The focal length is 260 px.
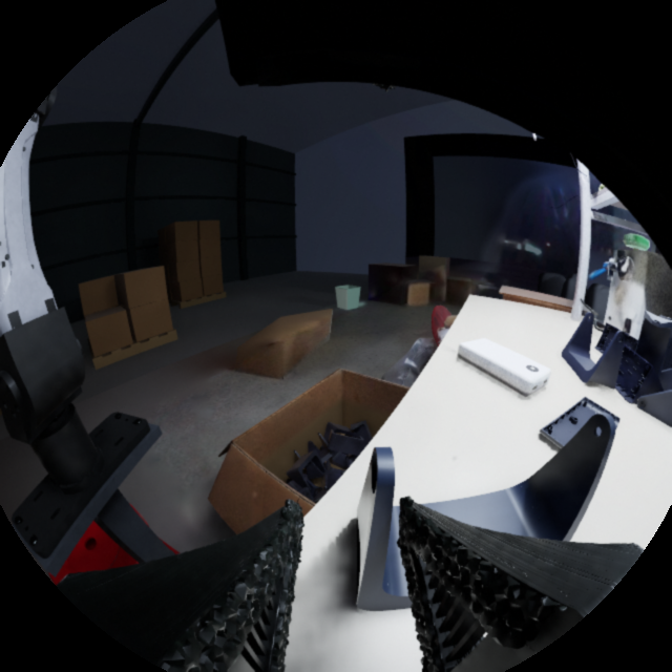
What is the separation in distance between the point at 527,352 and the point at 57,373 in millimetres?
654

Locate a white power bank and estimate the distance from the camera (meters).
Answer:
[502, 365], 0.311 meters

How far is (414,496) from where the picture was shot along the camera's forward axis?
168 millimetres

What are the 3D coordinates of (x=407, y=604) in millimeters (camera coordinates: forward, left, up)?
(82, -39, -146)

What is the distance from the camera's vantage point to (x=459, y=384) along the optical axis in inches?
12.73

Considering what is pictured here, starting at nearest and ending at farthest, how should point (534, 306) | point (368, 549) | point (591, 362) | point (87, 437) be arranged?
1. point (368, 549)
2. point (87, 437)
3. point (591, 362)
4. point (534, 306)

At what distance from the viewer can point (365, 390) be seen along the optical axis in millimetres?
1109

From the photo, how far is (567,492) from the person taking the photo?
0.294ft

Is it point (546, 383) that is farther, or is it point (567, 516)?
point (546, 383)

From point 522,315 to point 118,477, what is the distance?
0.98 meters

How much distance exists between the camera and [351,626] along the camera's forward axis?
0.08m

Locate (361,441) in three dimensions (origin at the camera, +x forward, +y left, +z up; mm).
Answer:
(968, -102, -419)

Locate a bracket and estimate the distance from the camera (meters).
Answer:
(584, 368), 0.297 meters

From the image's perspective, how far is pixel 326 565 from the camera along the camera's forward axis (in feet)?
0.38

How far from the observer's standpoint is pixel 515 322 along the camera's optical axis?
60.3 cm

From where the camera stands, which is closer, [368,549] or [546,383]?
[368,549]

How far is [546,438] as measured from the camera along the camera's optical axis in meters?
0.20

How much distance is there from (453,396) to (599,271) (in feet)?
2.66

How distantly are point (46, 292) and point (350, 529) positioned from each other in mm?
284
